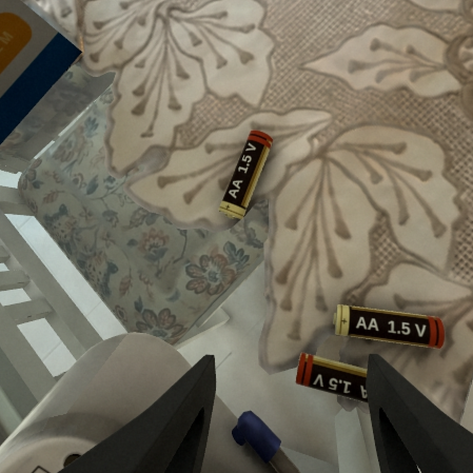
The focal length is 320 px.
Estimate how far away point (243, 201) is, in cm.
17.1
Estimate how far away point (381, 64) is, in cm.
18.7
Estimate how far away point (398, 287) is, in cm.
16.4
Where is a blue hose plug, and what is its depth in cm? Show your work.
Position in the image: (258, 441)
Edge pixels: (238, 420), (273, 455)
Apparent span = √((273 - 238)² + (455 - 420)²) = 49 px
Physical span ≈ 2.1 cm
Depth = focal length · physical span / apparent span = 320 · 2.1 / 49 = 13.7 cm
